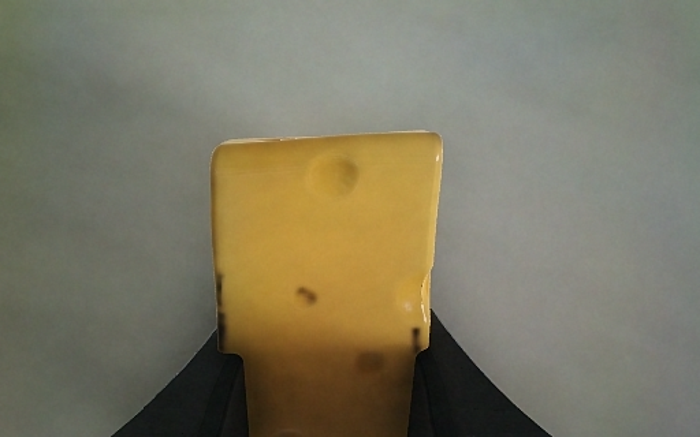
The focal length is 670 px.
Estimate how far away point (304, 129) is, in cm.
16.1
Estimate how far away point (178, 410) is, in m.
0.088
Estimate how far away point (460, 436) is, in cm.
8.2
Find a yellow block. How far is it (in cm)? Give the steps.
Location: (295, 275)
Edge pixels: (214, 283), (429, 283)
Size in pixels = 429 − 214 = 215 px
True size ≈ 3.2 cm
Distance from the camera = focal length × true size ÷ size in pixels = 670 × 3.2 ÷ 215 = 10.0 cm
